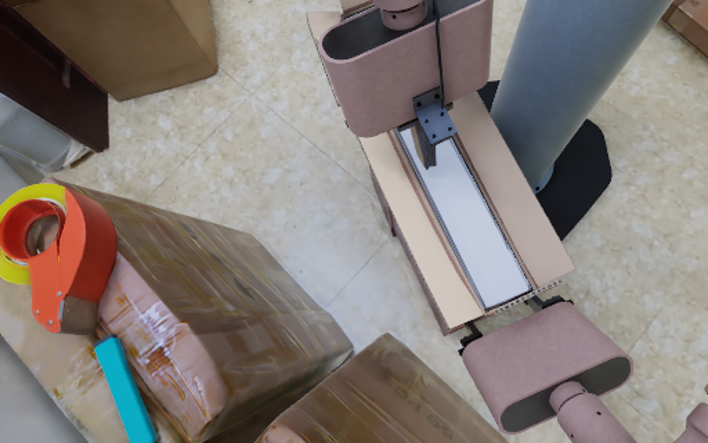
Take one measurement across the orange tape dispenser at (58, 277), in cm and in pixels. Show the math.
Actual size ≈ 18.5 cm
Edge pixels: (58, 185), (58, 333)
Size in pixels = 333 − 185 = 148 px
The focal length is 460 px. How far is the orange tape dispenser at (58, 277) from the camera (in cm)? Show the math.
Distance from the camera = focal length × actual size / size in pixels = 460 × 18.5 / 148 = 57.5 cm
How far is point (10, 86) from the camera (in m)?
1.054
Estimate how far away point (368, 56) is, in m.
0.371
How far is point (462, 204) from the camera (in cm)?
56.6
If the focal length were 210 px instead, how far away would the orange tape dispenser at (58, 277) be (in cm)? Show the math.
Distance from the camera = focal length × actual size / size in pixels = 210 × 18.5 / 148 = 26.2 cm
